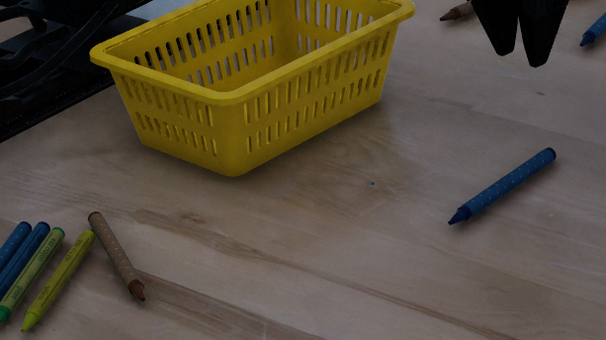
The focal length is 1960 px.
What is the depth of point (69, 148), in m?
1.11
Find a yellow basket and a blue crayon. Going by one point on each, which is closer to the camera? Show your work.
Yellow basket: at (208, 118), depth ≈ 104.3 cm
Blue crayon: at (602, 25), depth ≈ 119.5 cm
Depths: 104.3 < 119.5
Closer to the camera: yellow basket
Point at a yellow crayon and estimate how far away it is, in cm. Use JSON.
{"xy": [41, 305], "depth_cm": 93.4}
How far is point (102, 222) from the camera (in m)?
1.00
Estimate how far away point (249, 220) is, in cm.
101.3
